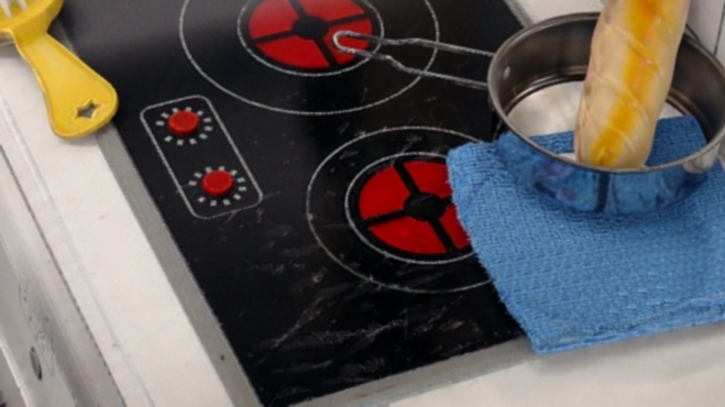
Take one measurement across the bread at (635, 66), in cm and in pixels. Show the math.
Real span ~ 3.3 cm
Endpoints: (590, 56), (672, 75)
Span in pixels = sqrt((672 - 590)**2 + (75 - 56)**2) = 84 px
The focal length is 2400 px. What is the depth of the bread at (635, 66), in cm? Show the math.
Depth = focal length * real span / span in pixels = 2400 * 3.3 / 84 = 94.3 cm
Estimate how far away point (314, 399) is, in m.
0.850
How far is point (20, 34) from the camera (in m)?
0.969
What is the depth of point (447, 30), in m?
1.007
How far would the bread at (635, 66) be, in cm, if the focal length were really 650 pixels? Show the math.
Depth = focal length * real span / span in pixels = 650 * 3.3 / 84 = 25.5 cm
